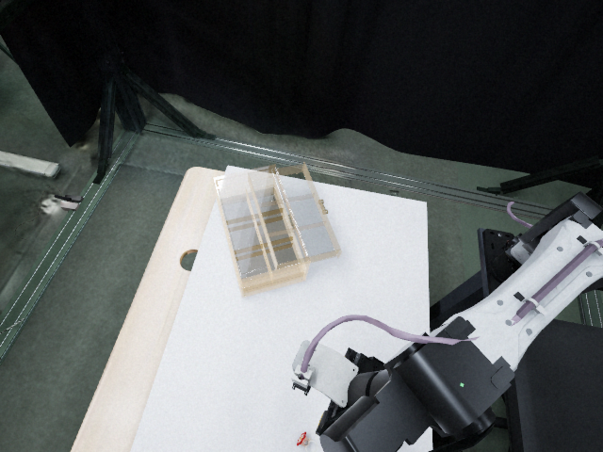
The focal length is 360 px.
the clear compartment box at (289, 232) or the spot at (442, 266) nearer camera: The clear compartment box at (289, 232)
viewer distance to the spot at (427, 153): 174 centimeters
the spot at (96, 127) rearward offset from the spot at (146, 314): 98 centimeters
